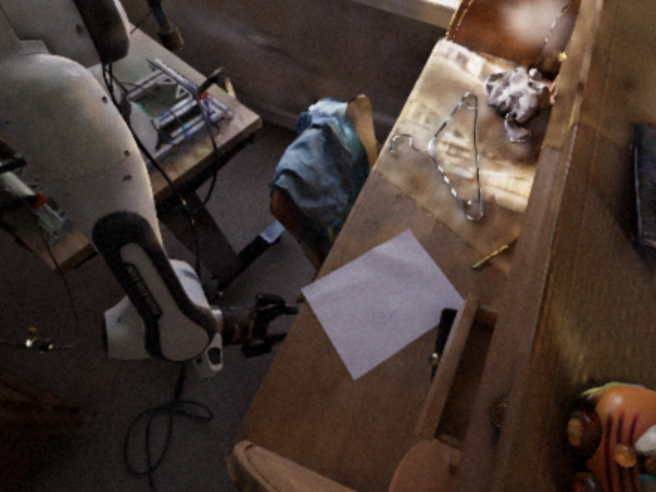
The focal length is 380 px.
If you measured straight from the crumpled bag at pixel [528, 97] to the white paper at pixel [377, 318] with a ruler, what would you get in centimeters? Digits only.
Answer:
68.3
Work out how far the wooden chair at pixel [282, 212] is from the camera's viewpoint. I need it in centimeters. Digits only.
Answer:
93.0
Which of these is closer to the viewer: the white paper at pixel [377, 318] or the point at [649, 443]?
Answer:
point at [649, 443]
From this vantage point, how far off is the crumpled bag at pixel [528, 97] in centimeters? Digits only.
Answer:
91.0
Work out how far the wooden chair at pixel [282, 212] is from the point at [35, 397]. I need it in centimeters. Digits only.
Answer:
108.7
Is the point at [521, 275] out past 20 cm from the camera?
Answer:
yes
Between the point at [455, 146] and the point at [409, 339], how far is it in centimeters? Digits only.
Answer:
52.5
